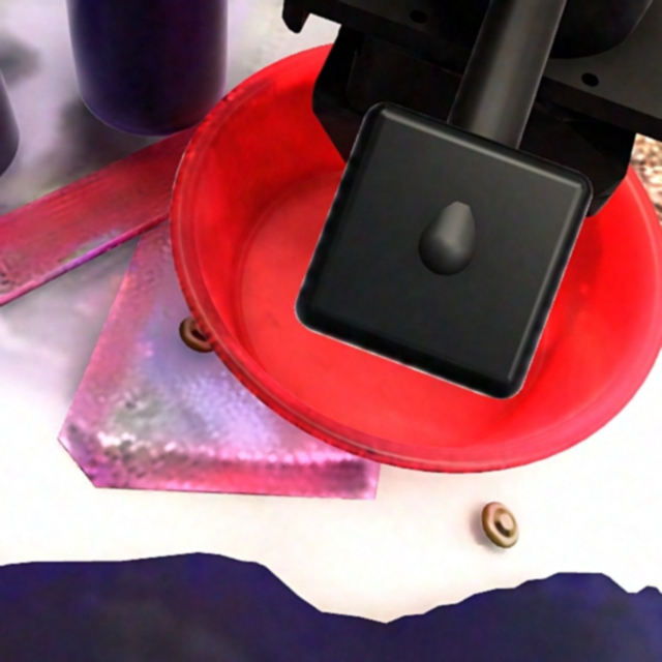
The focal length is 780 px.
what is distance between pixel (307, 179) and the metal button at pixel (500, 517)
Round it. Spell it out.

fourteen centimetres

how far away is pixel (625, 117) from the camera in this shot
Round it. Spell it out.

seventeen centimetres

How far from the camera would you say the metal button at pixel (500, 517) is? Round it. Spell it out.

twenty-five centimetres

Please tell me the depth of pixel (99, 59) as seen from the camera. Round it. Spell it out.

twenty-seven centimetres

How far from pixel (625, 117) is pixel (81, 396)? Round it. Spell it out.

eighteen centimetres

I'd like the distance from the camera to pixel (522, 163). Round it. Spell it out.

thirteen centimetres

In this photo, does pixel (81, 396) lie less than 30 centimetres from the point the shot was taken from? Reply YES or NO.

YES

